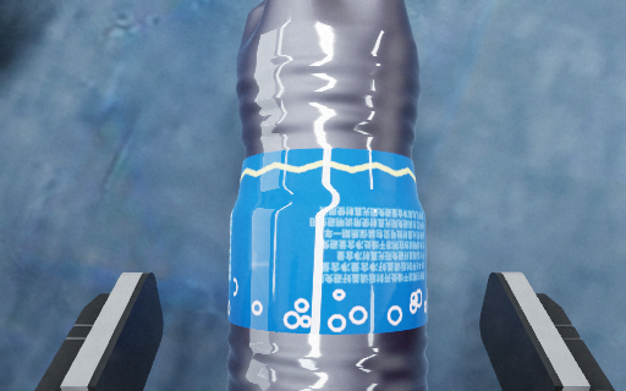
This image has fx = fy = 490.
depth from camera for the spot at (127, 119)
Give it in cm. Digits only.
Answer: 17.5
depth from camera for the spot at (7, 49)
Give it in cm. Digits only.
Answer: 17.8
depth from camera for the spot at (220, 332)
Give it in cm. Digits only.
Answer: 16.7
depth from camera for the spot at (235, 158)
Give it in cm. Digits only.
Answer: 17.3
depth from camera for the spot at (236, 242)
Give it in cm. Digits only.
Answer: 12.9
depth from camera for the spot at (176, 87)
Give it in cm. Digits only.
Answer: 17.6
